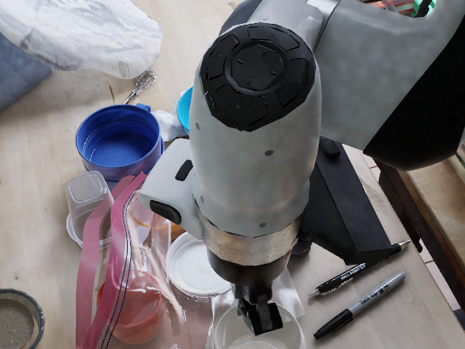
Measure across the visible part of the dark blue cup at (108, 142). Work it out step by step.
True size ≈ 10.9 cm
Edge pixels: (76, 146), (160, 138)
Apparent size = √((160 - 76)² + (146 - 138)²) = 84 px
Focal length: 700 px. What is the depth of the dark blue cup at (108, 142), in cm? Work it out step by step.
Depth = focal length · true size / apparent size = 700 · 10.9 / 84 = 90.8 cm
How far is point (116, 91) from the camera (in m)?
1.044
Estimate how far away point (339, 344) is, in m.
0.785
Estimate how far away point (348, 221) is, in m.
0.561
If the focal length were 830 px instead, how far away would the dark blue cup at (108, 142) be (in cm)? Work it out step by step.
Depth = focal length · true size / apparent size = 830 · 10.9 / 84 = 107.7 cm
